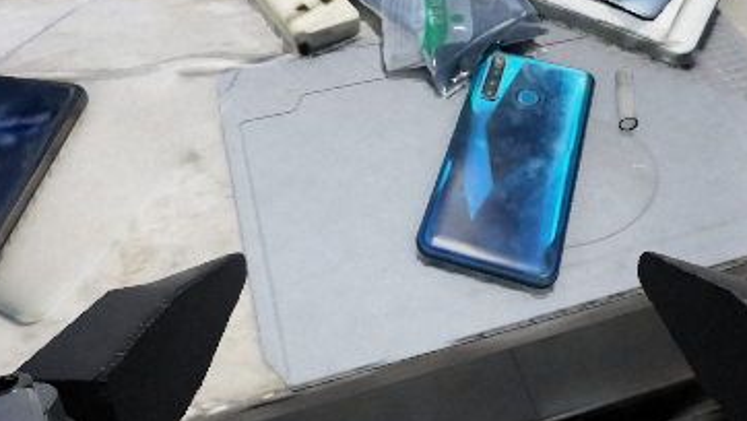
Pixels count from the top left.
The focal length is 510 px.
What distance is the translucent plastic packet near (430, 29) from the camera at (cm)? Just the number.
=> 32.4
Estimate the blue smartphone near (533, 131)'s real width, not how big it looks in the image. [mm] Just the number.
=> 75
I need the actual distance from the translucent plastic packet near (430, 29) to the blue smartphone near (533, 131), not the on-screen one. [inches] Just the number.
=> 3.7
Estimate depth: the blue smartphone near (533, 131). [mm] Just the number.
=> 301
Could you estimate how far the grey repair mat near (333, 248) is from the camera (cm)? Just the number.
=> 27.3
